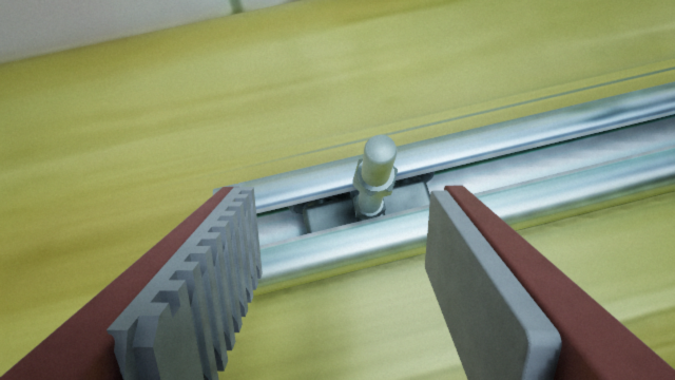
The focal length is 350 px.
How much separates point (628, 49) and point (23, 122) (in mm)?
408

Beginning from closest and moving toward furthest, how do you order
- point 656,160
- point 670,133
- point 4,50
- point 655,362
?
point 655,362, point 656,160, point 670,133, point 4,50

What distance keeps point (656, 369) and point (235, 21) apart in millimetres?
284

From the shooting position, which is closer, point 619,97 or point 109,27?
point 619,97

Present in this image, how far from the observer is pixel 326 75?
0.24 meters

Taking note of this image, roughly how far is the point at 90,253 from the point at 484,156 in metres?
0.22

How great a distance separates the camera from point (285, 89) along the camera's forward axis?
0.24 m

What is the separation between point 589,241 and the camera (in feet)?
0.65

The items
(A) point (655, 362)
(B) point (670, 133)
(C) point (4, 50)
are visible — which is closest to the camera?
(A) point (655, 362)

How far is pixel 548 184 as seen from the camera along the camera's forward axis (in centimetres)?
16.9

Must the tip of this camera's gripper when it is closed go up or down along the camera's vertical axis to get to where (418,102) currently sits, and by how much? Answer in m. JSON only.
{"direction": "up", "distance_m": 0.065}

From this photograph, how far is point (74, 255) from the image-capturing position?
203 millimetres

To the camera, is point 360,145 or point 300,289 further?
point 360,145

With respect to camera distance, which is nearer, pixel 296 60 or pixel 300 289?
pixel 300 289

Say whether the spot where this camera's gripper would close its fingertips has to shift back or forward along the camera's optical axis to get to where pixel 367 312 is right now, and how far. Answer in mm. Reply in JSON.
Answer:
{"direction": "forward", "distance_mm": 115}

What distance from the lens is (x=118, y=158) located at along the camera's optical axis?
22.3 cm

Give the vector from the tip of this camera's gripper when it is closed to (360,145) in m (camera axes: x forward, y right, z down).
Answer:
(0.147, 0.013, -0.037)

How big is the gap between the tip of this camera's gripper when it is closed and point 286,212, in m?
0.14

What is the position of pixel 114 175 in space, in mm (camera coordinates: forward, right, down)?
(219, -138, -9)

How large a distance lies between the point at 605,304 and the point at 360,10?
24.0cm

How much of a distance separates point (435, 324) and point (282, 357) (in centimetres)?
8.2

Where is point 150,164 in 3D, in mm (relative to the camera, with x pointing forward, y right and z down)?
(221, -117, -16)

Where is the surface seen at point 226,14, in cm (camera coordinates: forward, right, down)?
(27.6, -8.7, -13.7)

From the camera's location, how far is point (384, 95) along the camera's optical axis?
233 mm

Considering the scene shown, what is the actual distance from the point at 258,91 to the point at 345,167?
100 mm

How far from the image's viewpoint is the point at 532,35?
0.25 m

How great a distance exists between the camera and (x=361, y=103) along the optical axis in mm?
231
